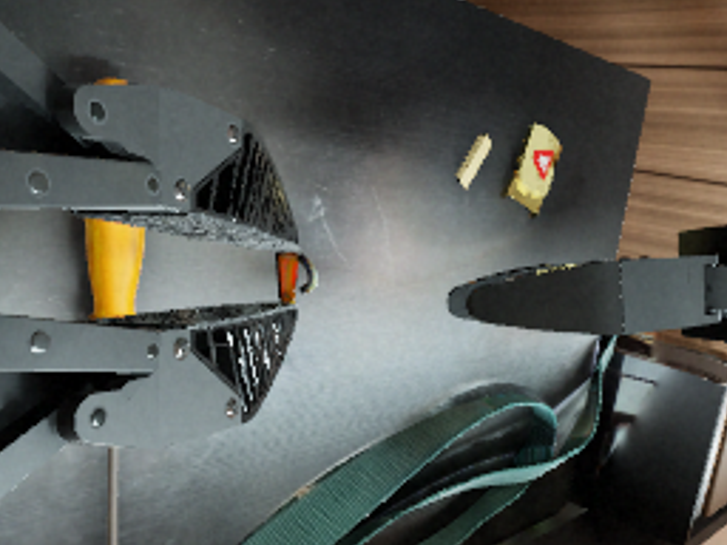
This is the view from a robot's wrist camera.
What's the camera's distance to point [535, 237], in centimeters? About 43.0 centimeters.
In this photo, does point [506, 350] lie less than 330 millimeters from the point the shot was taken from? No.
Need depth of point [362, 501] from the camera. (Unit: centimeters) About 36.8 centimeters.
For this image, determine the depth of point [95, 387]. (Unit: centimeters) About 12.8 centimeters.
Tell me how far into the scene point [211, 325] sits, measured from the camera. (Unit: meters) About 0.149 meters.
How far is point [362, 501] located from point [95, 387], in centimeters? About 27.1 centimeters.
